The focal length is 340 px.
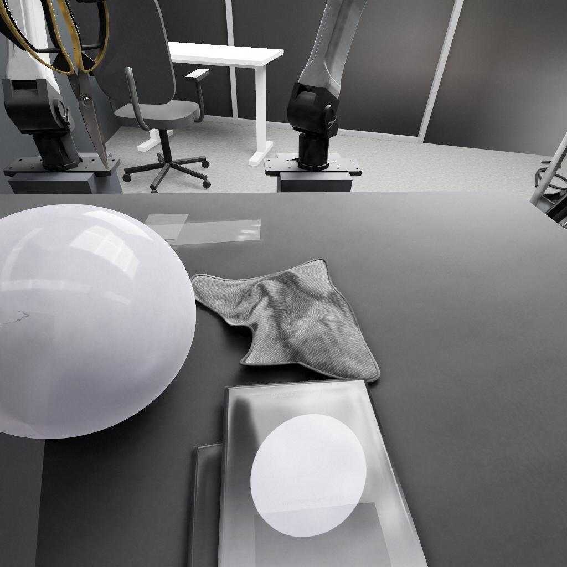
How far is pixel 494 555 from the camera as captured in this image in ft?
0.738

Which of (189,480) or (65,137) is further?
(65,137)

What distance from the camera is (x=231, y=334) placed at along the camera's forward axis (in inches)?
14.21

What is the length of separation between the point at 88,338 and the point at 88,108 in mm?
279

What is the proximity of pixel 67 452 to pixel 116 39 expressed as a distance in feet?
7.073

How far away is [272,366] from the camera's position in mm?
331

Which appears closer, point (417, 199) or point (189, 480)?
point (189, 480)

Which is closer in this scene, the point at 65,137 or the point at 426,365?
the point at 426,365

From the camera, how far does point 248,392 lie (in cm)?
29.6

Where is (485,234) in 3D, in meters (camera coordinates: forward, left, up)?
(0.526, -0.311, 0.075)

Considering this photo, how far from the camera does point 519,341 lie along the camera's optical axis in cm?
36.5

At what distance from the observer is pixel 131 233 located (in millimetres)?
238

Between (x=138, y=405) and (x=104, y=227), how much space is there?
12.3 centimetres

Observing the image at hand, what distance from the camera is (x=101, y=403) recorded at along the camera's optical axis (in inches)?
8.29

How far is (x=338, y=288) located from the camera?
0.421m

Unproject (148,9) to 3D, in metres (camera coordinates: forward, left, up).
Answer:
(1.650, 0.651, 1.324)

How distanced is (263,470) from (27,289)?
19.0cm
